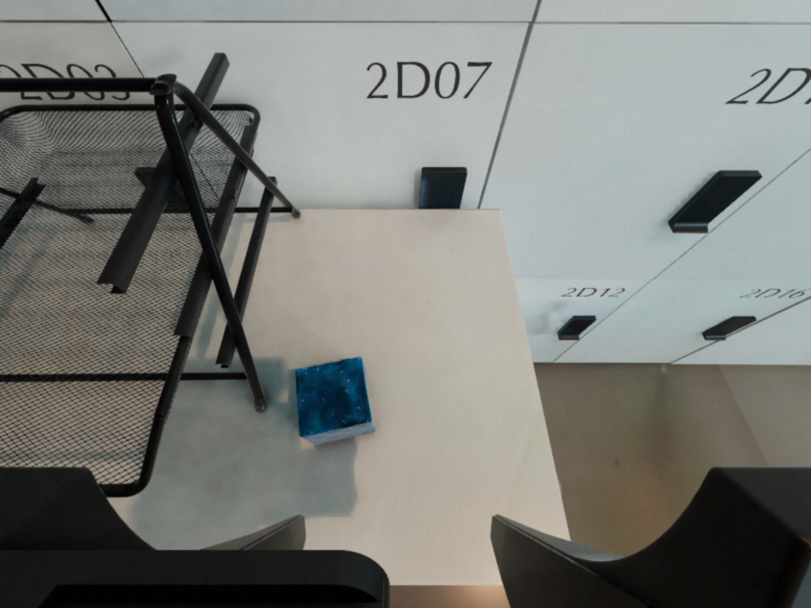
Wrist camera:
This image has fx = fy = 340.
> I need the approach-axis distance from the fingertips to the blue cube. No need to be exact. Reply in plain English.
The along-axis distance from the fingertips to the blue cube works out to 14cm.
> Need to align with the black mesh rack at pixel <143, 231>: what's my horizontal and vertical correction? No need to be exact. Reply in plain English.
Before approaching the black mesh rack, the arm must first move 14cm left and 10cm up.
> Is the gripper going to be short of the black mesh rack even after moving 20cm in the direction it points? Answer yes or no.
no
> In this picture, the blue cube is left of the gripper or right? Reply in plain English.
To reach the blue cube, the hand has to go left.
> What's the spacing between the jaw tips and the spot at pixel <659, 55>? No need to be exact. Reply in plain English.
The spot at pixel <659, 55> lies roughly 45cm from the fingertips.
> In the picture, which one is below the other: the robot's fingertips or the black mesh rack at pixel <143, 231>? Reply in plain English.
In the picture, the robot's fingertips are below the black mesh rack at pixel <143, 231>.
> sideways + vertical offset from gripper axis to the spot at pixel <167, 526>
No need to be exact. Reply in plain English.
Aligning the claw with the spot at pixel <167, 526> in the end effector's frame takes 19cm left and 15cm down.
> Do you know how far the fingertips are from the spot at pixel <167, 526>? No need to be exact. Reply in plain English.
The gap from the gripper tips to the spot at pixel <167, 526> is around 27cm.
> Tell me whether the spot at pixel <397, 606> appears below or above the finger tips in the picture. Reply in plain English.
The spot at pixel <397, 606> appears below the finger tips in the picture.
